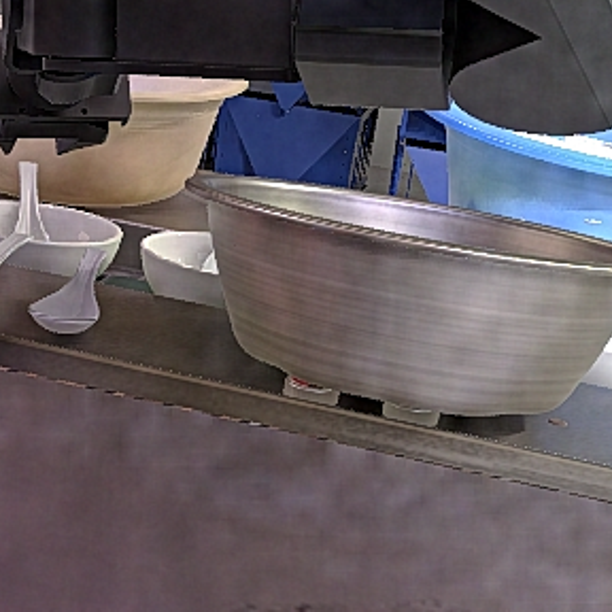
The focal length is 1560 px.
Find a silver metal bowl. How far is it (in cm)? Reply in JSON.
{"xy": [513, 334], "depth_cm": 73.8}
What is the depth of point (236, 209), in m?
0.777
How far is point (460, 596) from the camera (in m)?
0.950
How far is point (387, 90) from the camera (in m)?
0.825
